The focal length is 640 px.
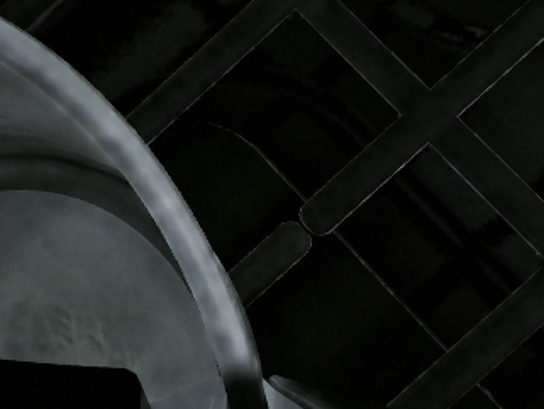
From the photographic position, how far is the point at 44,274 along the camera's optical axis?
15.8cm

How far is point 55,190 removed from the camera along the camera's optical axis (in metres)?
0.16

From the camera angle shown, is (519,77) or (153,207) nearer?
(153,207)

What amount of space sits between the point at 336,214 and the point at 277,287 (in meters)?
0.04

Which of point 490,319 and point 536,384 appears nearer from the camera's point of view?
point 490,319

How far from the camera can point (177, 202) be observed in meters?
0.07

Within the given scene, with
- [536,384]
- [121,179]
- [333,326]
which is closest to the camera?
[121,179]

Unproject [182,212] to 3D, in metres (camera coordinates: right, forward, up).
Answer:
(-0.011, 0.075, -0.001)

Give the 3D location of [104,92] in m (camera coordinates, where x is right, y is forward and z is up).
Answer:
(-0.064, 0.239, 0.043)

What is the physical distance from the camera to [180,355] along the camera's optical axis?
0.498ft

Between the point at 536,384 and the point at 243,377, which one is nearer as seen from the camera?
the point at 243,377

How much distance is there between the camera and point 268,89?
9.08 inches

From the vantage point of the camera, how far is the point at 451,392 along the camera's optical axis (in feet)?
0.53

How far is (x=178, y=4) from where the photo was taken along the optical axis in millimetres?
241

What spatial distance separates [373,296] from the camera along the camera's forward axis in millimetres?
195

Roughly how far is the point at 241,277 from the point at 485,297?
0.10 metres

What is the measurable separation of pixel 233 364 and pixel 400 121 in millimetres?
111

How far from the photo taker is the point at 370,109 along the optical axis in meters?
0.23

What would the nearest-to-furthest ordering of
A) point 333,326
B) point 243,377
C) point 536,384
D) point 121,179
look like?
point 243,377 → point 121,179 → point 333,326 → point 536,384

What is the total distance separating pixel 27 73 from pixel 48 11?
114 millimetres

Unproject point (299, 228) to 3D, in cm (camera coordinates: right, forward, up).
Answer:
(0.7, 16.8, -0.6)

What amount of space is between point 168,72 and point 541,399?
17.0 centimetres

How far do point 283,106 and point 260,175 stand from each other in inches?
1.57
